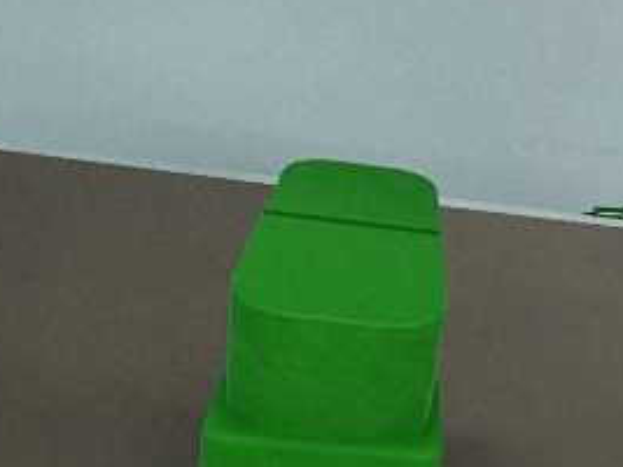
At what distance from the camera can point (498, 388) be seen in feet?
0.792

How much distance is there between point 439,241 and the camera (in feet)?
0.361

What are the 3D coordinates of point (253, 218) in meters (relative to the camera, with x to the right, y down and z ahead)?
(-0.024, -0.006, 0.360)

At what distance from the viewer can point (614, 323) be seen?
28.6 centimetres

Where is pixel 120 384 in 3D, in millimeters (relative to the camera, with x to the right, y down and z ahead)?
(-54, 45, 235)

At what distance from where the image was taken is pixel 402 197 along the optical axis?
12.6 centimetres

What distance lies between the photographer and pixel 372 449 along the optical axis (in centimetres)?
9.2

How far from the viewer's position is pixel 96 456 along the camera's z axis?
205mm

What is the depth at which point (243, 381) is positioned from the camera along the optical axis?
9.4 cm

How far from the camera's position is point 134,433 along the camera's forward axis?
0.704ft
